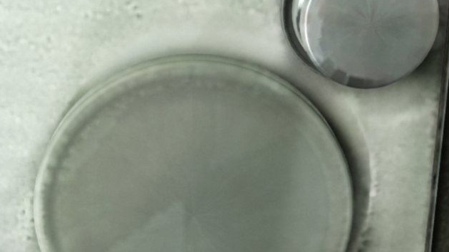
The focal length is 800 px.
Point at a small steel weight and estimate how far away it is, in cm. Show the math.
Position in the image: (390, 23)
Edges: (292, 22), (439, 22)
Size in the image = 439 - 292 = 147 px
Real size: about 1.9 cm
Depth = focal length * real size / size in the image = 800 * 1.9 / 147 = 10.3 cm
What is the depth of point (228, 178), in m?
0.112
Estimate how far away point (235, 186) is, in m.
0.112
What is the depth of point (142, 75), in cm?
10.6
